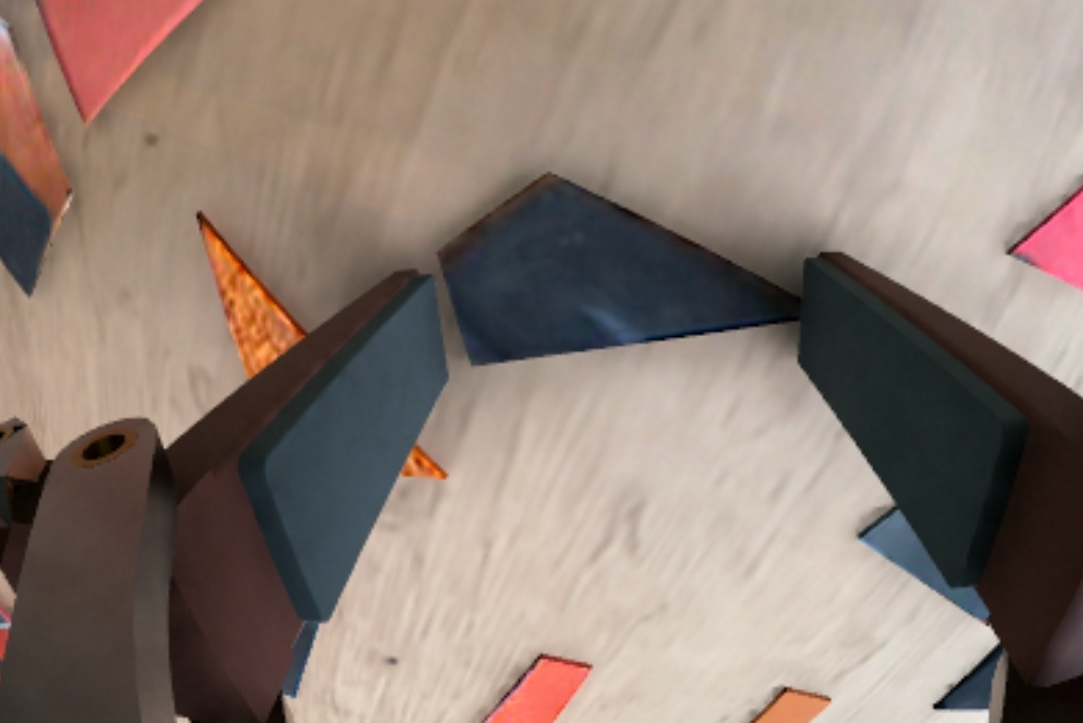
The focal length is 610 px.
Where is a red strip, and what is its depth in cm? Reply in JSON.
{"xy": [533, 693], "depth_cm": 14.2}
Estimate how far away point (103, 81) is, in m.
0.082
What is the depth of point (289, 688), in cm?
14.5
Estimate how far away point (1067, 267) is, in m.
0.099
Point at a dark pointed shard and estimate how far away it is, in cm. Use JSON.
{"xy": [497, 275], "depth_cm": 9.9}
